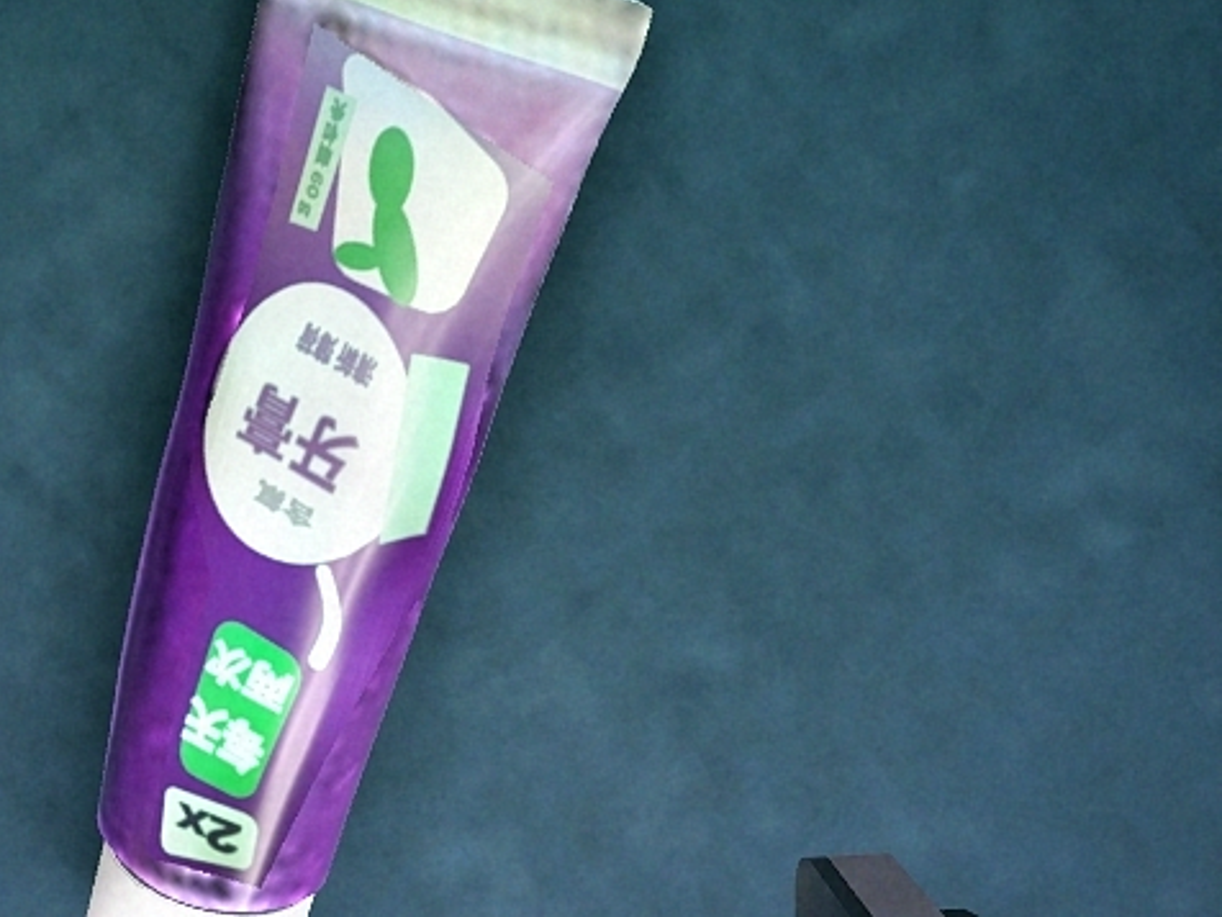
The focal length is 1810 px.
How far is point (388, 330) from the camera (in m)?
0.24
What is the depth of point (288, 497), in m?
0.24
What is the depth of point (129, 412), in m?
0.27
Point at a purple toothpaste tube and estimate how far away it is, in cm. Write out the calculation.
Position in the image: (468, 168)
Edge pixels: (187, 365), (474, 475)
Apparent span = √((474 - 187)² + (475 - 365)²) = 307 px
True span ≈ 4.2 cm
Depth = focal length · true span / apparent span = 1810 · 4.2 / 307 = 24.8 cm
